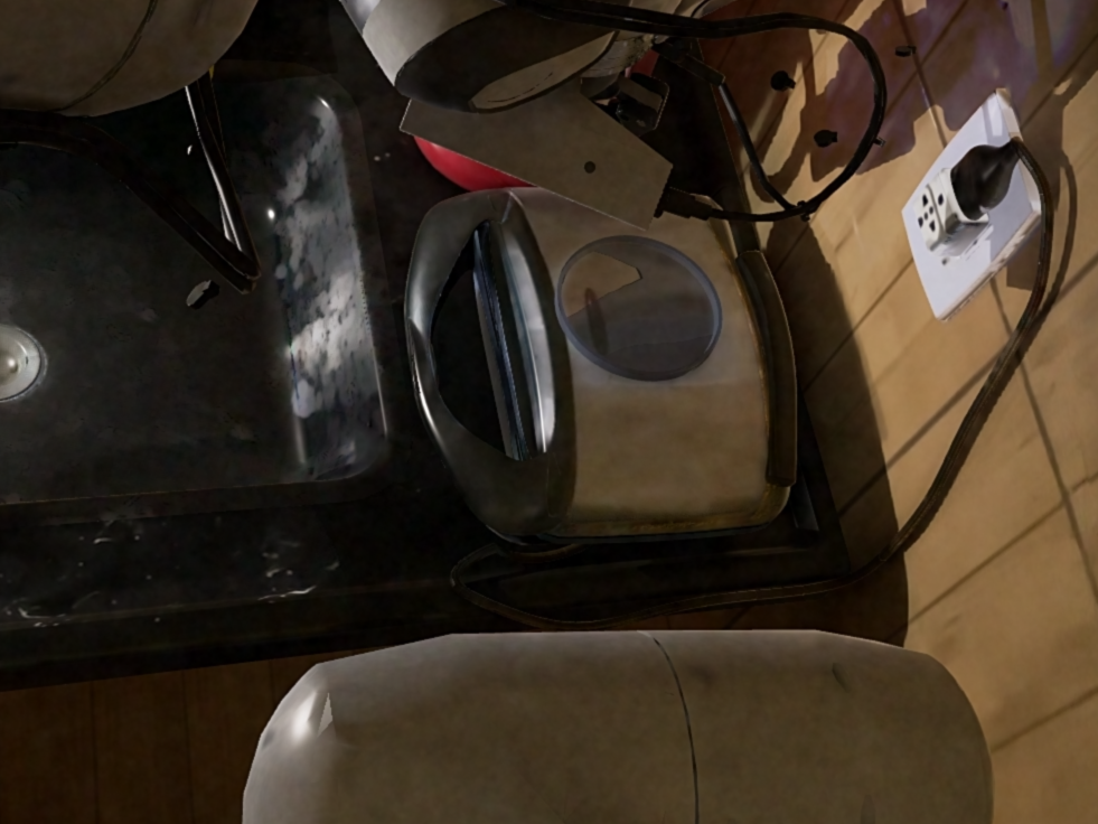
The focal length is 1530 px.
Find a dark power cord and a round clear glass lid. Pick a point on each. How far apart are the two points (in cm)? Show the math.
Dark power cord: at (938, 485), depth ≈ 87.2 cm
Round clear glass lid: at (626, 321), depth ≈ 91.5 cm
Difference in the image plane ≈ 20.4 cm
Depth difference = 91.5 - 87.2 = 4.3 cm
Total distance = sqrt(difference in the image plane^2 + depth difference^2) = sqrt(20.4^2 + 4.3^2) = 20.8 cm
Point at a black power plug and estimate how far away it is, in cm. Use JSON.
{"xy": [973, 175], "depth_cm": 79.6}
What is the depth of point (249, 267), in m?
0.451
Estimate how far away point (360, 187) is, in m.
1.019
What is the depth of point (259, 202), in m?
1.097
